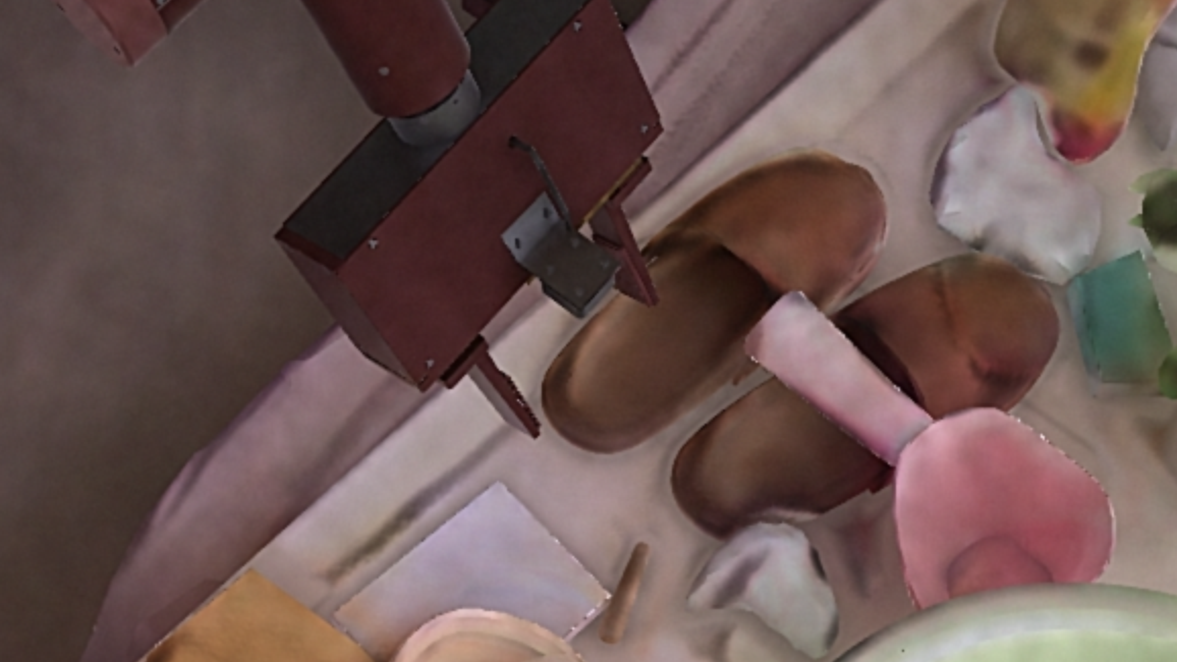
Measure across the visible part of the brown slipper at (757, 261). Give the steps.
Physical size ≈ 25.3 cm
Edges: (550, 424), (870, 173)
Size in pixels = sqrt((870 - 550)^2 + (424 - 173)^2) = 407 px
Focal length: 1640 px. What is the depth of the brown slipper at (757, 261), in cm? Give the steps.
Distance = focal length * physical size / size in pixels = 1640 * 25.3 / 407 = 101.9 cm
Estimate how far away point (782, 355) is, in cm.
88.8
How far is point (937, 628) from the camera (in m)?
0.78
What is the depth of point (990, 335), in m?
0.93
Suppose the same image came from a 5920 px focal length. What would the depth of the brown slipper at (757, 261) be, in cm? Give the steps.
Distance = focal length * physical size / size in pixels = 5920 * 25.3 / 407 = 368.0 cm
